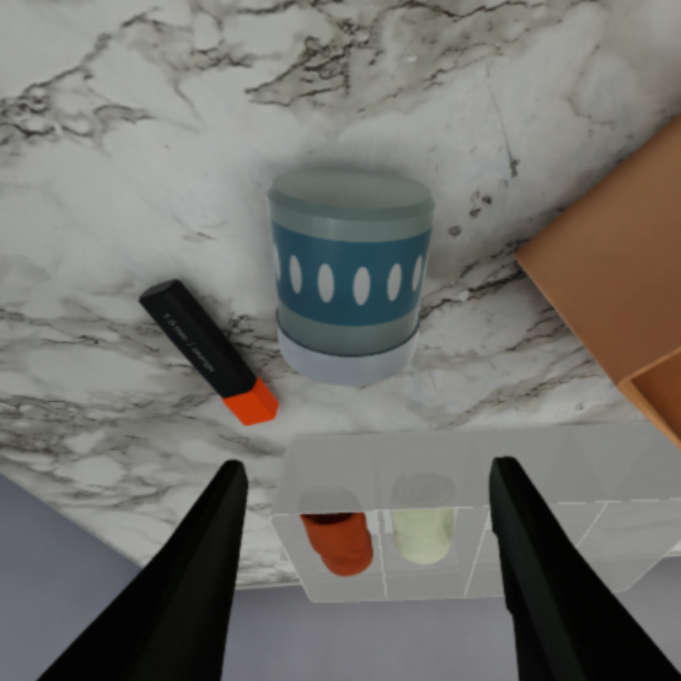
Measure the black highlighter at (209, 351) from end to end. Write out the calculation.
True span ≈ 7.6 cm
Opposite edges: (155, 286), (244, 393)
Apparent span = √((244 − 155)² + (393 − 286)²) = 139 px
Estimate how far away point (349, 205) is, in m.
0.10
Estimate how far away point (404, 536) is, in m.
0.29
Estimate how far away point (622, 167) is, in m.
0.15
